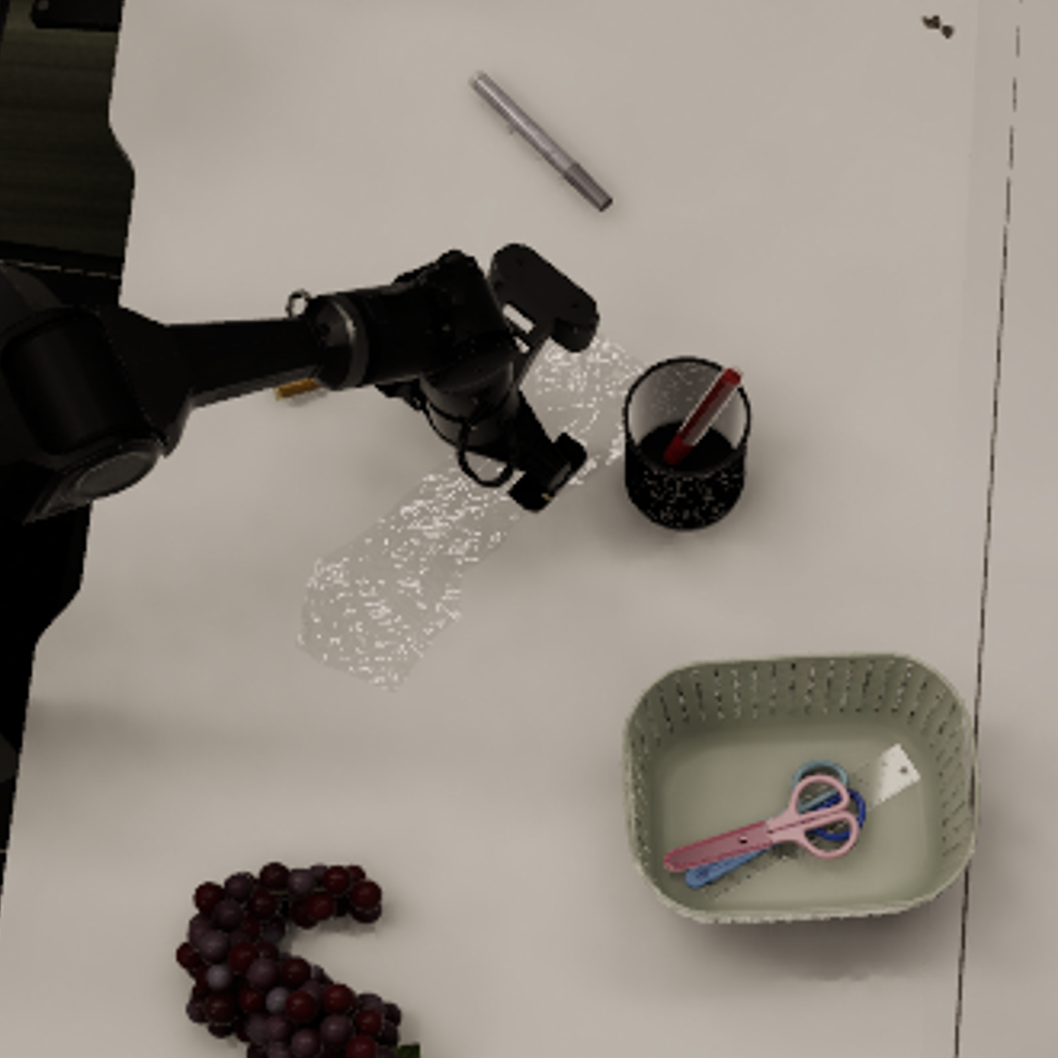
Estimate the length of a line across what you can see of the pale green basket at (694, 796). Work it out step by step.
True size ≈ 22.5 cm
Edges: (622, 797), (977, 776)
Size in pixels = √((977 − 622)² + (797 − 776)²) = 356 px
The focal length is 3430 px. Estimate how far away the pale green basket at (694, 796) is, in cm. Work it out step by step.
Depth = focal length × true size / size in pixels = 3430 × 22.5 / 356 = 216.8 cm
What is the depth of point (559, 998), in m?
2.206
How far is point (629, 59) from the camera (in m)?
2.407
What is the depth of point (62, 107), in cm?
319.4
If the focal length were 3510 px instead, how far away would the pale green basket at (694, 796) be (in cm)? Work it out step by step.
Depth = focal length × true size / size in pixels = 3510 × 22.5 / 356 = 221.8 cm
